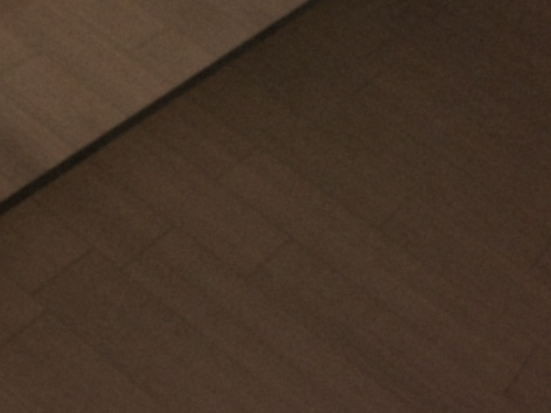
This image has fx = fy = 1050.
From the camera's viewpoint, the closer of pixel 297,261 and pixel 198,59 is pixel 297,261.
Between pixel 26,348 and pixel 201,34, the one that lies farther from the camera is pixel 201,34.
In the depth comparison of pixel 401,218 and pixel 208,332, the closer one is pixel 208,332.
